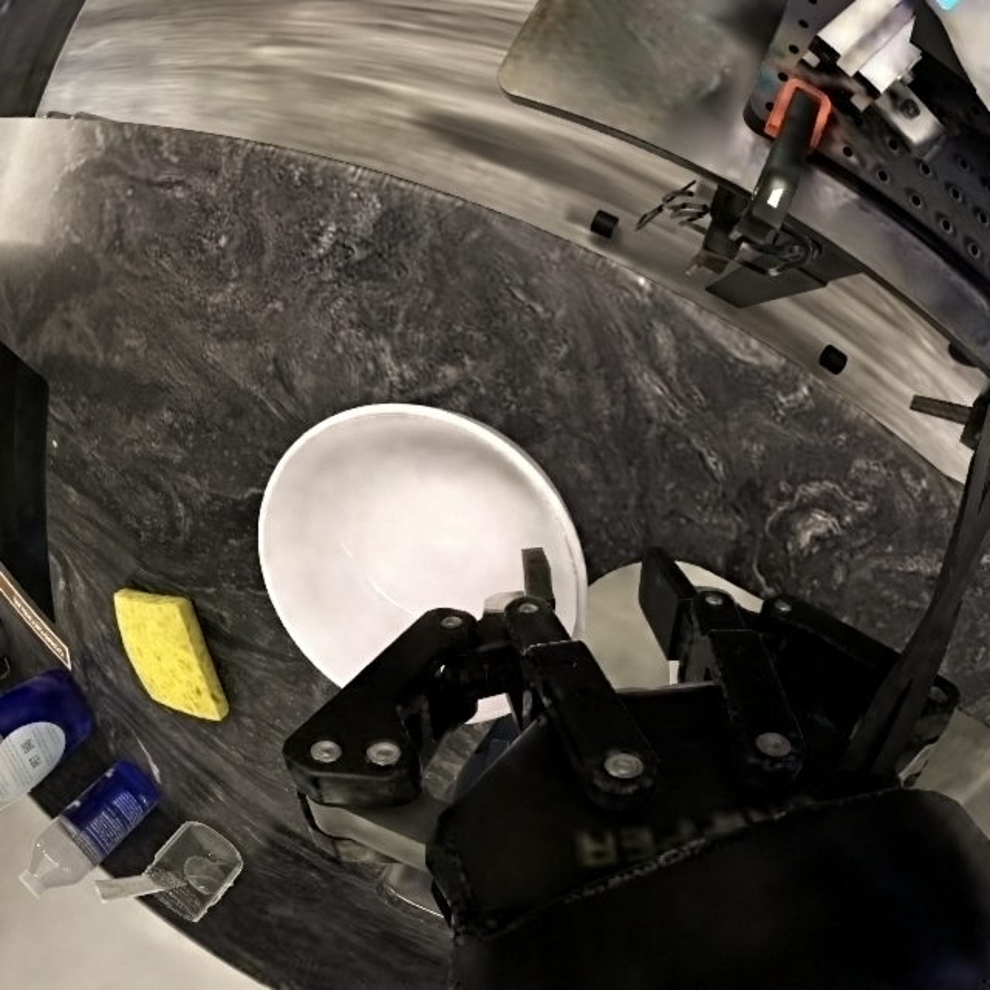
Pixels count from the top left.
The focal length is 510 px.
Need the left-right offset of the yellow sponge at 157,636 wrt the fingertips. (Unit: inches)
The off-center distance of the yellow sponge at 157,636 from the gripper centerline is 9.4 inches left.
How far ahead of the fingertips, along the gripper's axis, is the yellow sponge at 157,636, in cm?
Ignoring sideways offset, the yellow sponge at 157,636 is ahead of the fingertips along the gripper's pointing direction by 6.6 centimetres.
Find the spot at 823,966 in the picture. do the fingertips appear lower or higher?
The fingertips are higher in the picture.
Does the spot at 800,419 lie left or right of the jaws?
Aligning the TCP with the spot at 800,419 requires a shift to the right.
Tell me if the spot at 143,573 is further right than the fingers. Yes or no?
No
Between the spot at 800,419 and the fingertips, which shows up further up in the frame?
The spot at 800,419 is further up in the frame.
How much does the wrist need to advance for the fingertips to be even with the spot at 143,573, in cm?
The gripper's remaining advance to be level with the spot at 143,573 is 9.2 centimetres.
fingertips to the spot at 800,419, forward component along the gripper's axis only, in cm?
Along the gripper's pointing direction, the spot at 800,419 lies ahead of the fingertips by 1.4 centimetres.
